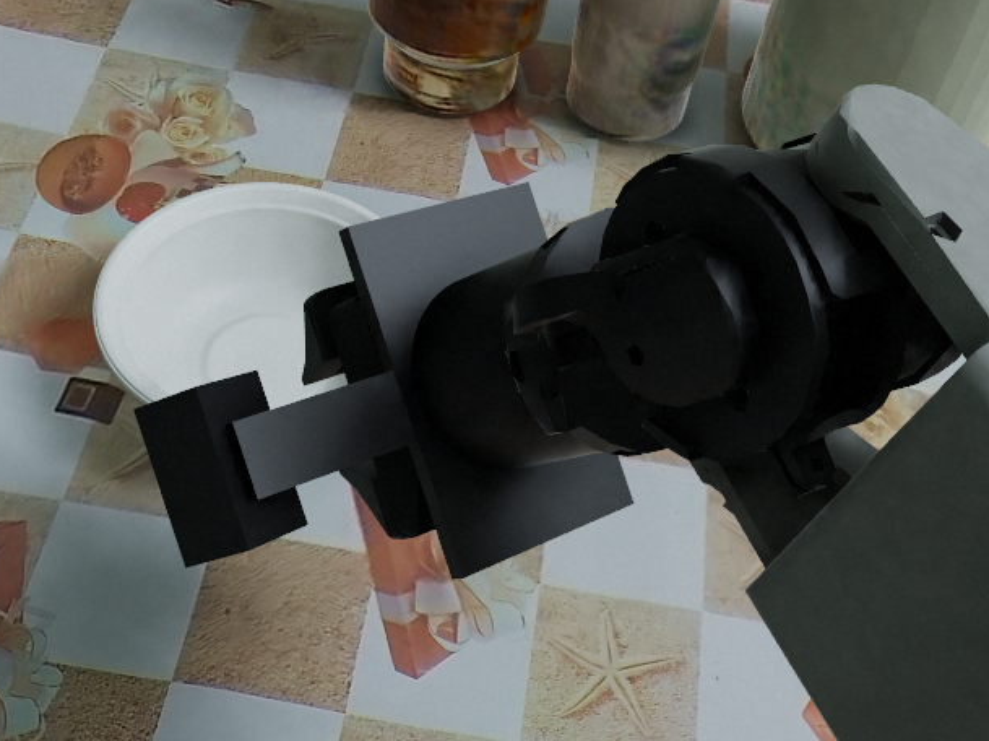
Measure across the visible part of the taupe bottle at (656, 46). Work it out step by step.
Physical size ≈ 6.6 cm
Edges: (573, 32), (704, 55)
Size in the image = √((704 − 573)² + (55 − 32)²) = 133 px
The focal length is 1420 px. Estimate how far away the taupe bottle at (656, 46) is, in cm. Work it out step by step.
Distance = focal length × physical size ÷ size in the image = 1420 × 6.6 ÷ 133 = 70.5 cm
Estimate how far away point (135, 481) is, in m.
0.57
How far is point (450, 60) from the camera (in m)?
0.69
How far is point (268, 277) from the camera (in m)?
0.64
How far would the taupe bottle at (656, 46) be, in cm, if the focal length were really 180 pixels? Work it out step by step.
Distance = focal length × physical size ÷ size in the image = 180 × 6.6 ÷ 133 = 8.9 cm
